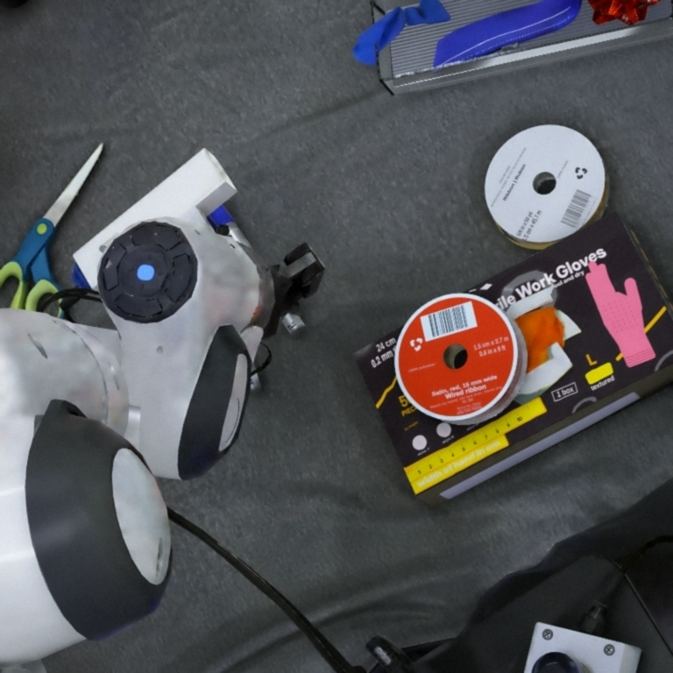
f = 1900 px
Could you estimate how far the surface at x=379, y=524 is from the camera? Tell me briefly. Its depth is about 5.1 ft.
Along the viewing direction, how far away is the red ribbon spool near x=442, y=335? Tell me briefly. The red ribbon spool near x=442, y=335 sits about 4.9 ft away.
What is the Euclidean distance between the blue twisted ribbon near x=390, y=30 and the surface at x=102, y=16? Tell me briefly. 1.0 ft
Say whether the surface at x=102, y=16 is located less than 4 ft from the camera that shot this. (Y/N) N
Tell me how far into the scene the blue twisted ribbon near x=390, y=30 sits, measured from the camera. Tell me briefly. Looks like 5.3 ft.
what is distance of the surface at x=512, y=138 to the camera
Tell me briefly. That's 5.1 ft.
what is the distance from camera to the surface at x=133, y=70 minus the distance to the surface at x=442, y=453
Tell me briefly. Roughly 0.8 ft farther from the camera.
